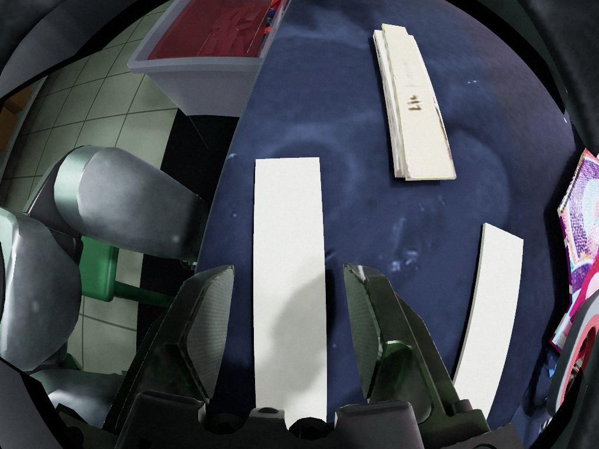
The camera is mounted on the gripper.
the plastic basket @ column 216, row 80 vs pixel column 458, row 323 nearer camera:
pixel column 458, row 323
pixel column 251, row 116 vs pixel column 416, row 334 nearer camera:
pixel column 416, row 334
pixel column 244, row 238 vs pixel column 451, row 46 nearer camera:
pixel column 244, row 238
